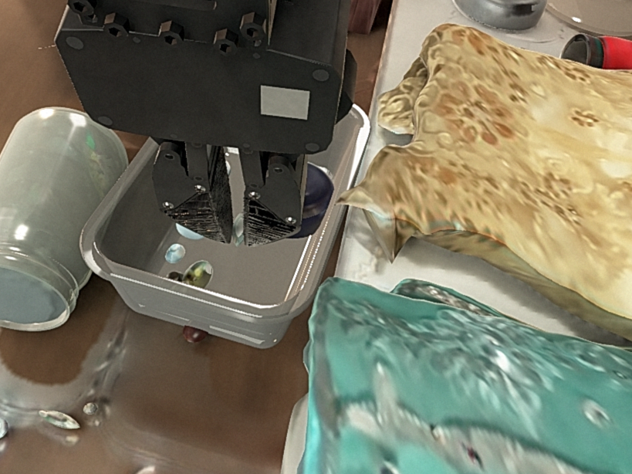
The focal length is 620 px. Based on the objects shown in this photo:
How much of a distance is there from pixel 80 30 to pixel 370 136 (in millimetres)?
229

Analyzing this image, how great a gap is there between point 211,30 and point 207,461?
0.726ft

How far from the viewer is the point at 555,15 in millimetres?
500

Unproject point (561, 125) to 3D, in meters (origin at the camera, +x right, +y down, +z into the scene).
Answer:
(0.136, -0.062, 0.341)

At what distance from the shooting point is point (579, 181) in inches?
12.38

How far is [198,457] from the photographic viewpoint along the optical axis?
0.295 meters

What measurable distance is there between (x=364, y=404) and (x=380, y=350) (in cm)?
2.0

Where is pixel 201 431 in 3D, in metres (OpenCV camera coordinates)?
(-0.056, 0.096, 0.303)

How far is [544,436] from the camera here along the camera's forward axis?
217 millimetres

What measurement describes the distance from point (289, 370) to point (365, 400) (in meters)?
0.114

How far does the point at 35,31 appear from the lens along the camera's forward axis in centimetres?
50.2

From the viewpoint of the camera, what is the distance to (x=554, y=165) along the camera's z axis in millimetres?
323

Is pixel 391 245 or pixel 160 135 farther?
pixel 391 245

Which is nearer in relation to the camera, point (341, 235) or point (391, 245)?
point (391, 245)

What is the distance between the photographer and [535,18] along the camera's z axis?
470 mm

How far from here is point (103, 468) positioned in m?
0.287

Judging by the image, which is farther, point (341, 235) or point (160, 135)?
point (341, 235)

